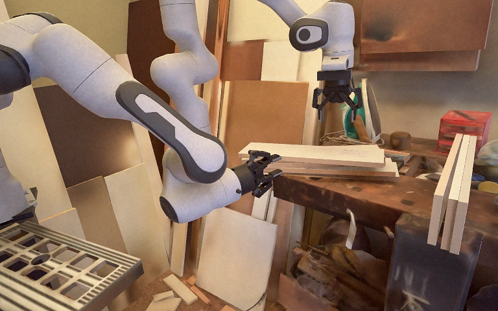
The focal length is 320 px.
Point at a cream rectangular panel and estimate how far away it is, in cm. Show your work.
Location: (226, 253)
Edge pixels: (228, 302), (243, 213)
Apparent size = sqrt((243 - 228)^2 + (302 - 213)^2) = 90 px
Physical size: about 45.5 cm
Depth = focal length * physical size / apparent size = 320 * 45.5 / 90 = 161.8 cm
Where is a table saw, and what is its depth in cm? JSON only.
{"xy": [17, 300], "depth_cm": 53.0}
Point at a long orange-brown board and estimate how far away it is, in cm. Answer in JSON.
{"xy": [217, 91], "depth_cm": 169.2}
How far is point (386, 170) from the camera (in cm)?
92.1
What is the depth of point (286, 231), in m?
1.49
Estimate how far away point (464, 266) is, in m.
0.65
